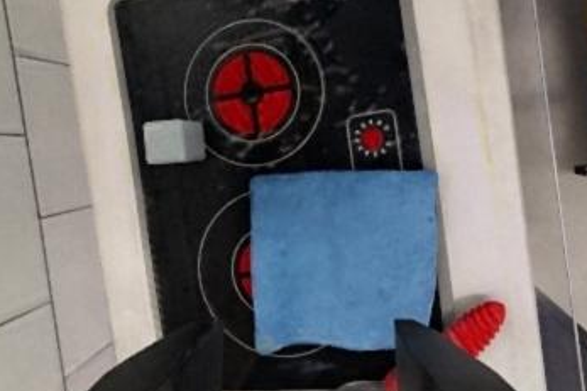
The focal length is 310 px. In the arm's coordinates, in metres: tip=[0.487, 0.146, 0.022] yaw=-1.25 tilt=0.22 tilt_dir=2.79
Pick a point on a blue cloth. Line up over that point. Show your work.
Blue cloth: at (342, 269)
Where the gripper would land: (340, 262)
Gap right in the image: about 0.002 m
Gap up in the image: about -0.005 m
Image right, in the arm's axes = (cos(yaw), sin(yaw)) = (cos(-1.25), sin(-1.25)) = (0.315, -0.949)
Image up, in the arm's axes = (-sin(yaw), cos(yaw)) = (0.949, 0.315)
Move = gap right * image right + gap up * image up = 0.002 * (0.315, -0.949) + (-0.005) * (0.949, 0.315) = (-0.004, -0.003) m
Goal = tip + move = (0.487, 0.146) + (-0.004, -0.003) = (0.483, 0.143) m
Distance to move = sqrt((-0.004)^2 + (-0.003)^2) = 0.005 m
Lined up before moving (within 0.02 m)? 0.005 < 0.02, so yes
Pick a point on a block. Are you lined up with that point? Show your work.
Block: at (181, 141)
Where the gripper would land: (340, 262)
Gap right in the image: about -0.088 m
Gap up in the image: about 0.070 m
Image right, in the arm's axes = (cos(yaw), sin(yaw)) = (cos(-1.25), sin(-1.25)) = (0.315, -0.949)
Image up, in the arm's axes = (-sin(yaw), cos(yaw)) = (0.949, 0.315)
Move = gap right * image right + gap up * image up = -0.088 * (0.315, -0.949) + 0.070 * (0.949, 0.315) = (0.039, 0.106) m
Goal = tip + move = (0.487, 0.146) + (0.039, 0.106) = (0.526, 0.252) m
Distance to move = sqrt(0.039^2 + 0.106^2) = 0.113 m
Lined up (within 0.02 m)? 0.113 >= 0.02, so no
